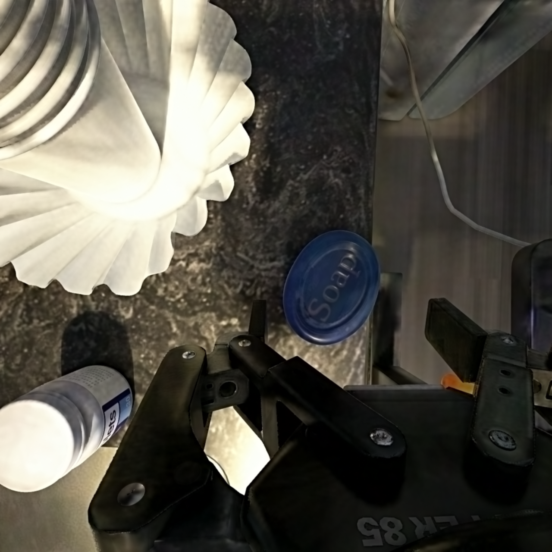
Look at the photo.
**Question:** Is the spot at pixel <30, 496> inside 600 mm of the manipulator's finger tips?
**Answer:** Yes

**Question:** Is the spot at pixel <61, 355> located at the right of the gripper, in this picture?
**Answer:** No

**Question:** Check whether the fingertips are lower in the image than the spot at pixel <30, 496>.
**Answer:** No

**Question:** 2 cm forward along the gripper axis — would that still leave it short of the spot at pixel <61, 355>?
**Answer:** Yes

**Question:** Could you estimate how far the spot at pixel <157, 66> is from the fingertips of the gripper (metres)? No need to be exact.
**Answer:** 0.20 m

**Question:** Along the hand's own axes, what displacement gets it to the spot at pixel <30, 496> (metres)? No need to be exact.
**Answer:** Left 0.31 m, then down 0.28 m, then forward 0.11 m

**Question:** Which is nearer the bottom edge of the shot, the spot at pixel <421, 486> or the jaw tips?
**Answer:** The spot at pixel <421, 486>

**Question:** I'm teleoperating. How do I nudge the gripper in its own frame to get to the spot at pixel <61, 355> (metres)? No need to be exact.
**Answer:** Left 0.18 m, then down 0.05 m, then forward 0.04 m

